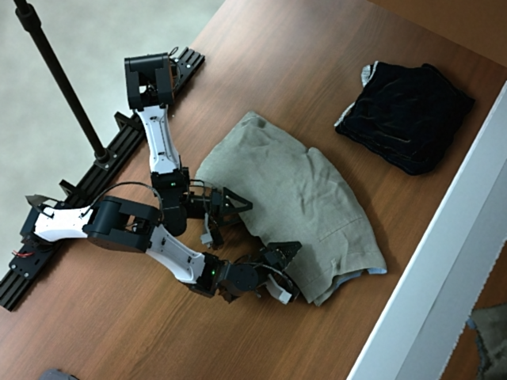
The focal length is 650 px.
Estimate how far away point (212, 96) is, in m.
1.756
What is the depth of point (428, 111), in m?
1.644
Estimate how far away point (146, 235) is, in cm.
126.7
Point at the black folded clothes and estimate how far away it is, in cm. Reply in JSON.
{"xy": [386, 119], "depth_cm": 162.7}
